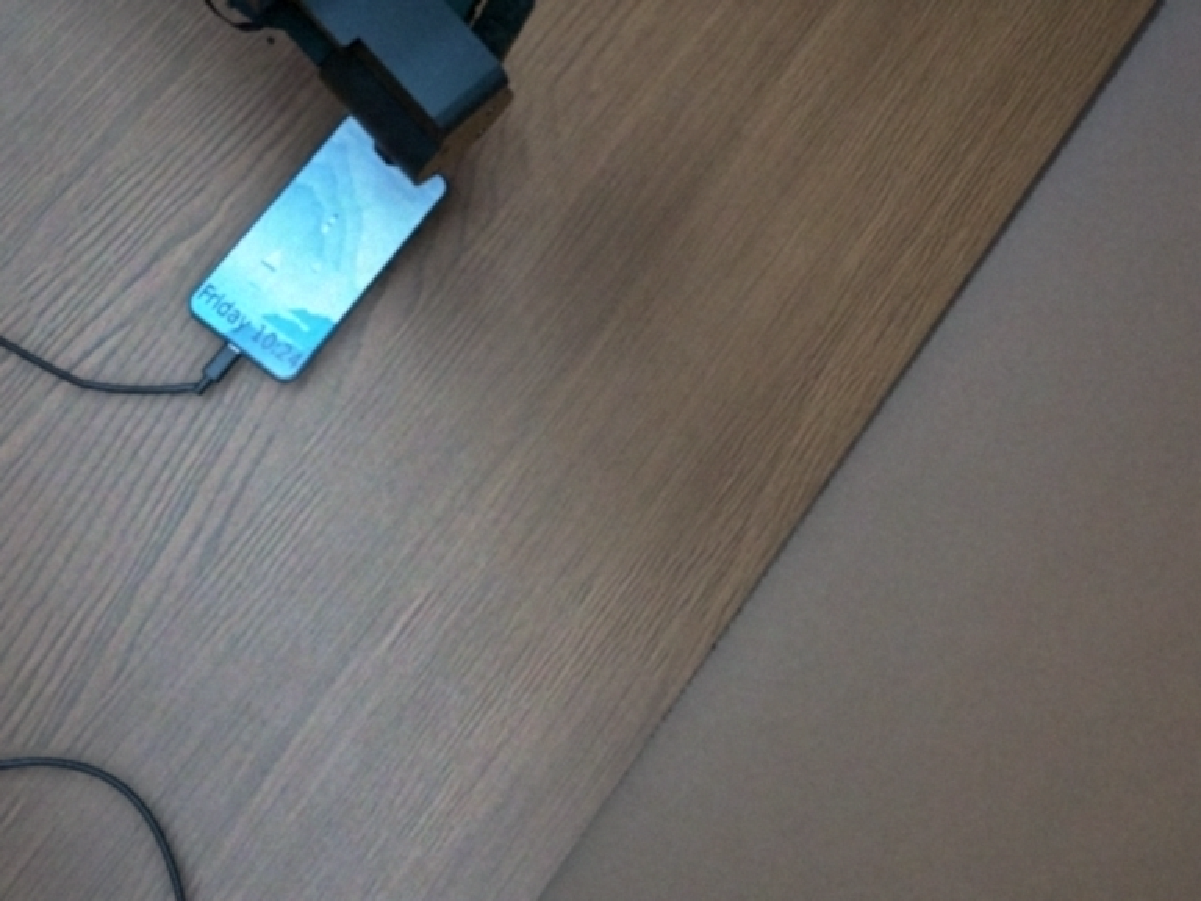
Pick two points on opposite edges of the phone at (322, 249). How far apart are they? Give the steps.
True size: about 7.7 cm
Opposite edges: (268, 205), (370, 289)
Apparent size = sqrt((370 - 268)^2 + (289 - 205)^2) = 132 px
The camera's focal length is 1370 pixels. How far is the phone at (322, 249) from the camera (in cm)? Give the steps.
Depth = focal length * true size / apparent size = 1370 * 7.7 / 132 = 79.9 cm
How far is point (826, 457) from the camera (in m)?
0.853
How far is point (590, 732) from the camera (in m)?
0.797
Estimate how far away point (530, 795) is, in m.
0.785
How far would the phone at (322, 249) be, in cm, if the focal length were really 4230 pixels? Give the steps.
Depth = focal length * true size / apparent size = 4230 * 7.7 / 132 = 246.8 cm
